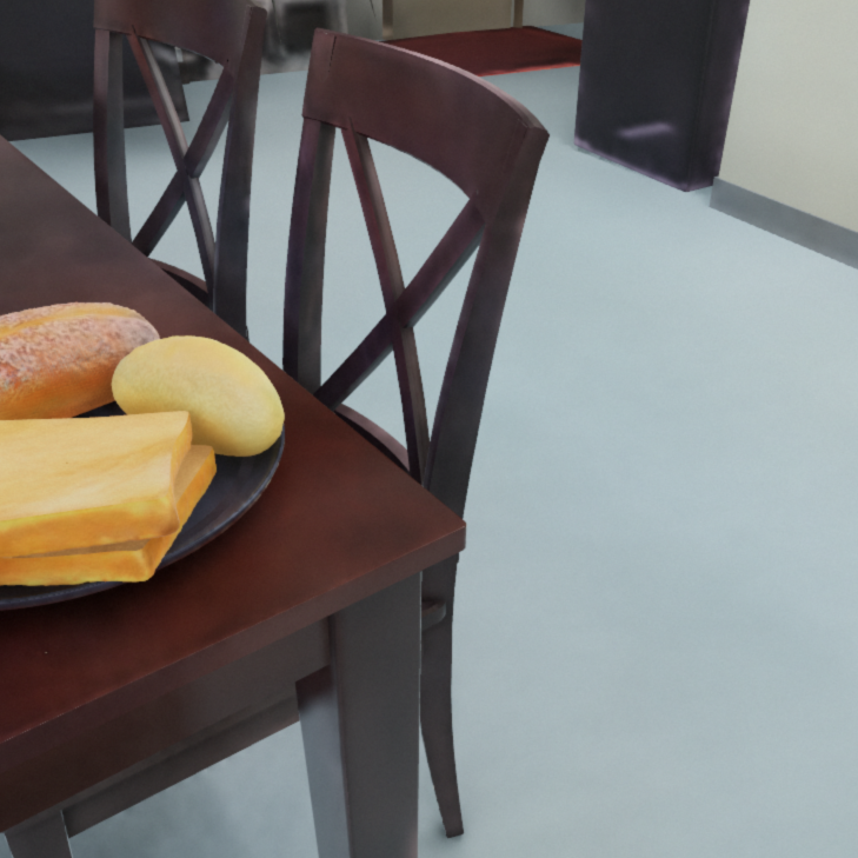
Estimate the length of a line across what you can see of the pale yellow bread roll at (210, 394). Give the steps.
Physical size ≈ 10.9 cm
Opposite edges: (126, 355), (282, 429)
Apparent size = √((282 − 126)² + (429 − 355)²) = 173 px
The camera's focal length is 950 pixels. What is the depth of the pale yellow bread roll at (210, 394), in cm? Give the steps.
Depth = focal length × physical size / apparent size = 950 × 10.9 / 173 = 59.9 cm
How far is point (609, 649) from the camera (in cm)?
151.0
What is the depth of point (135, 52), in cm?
131.3
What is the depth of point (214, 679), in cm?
51.0
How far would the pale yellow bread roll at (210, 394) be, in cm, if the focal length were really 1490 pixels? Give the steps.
Depth = focal length × physical size / apparent size = 1490 × 10.9 / 173 = 93.9 cm
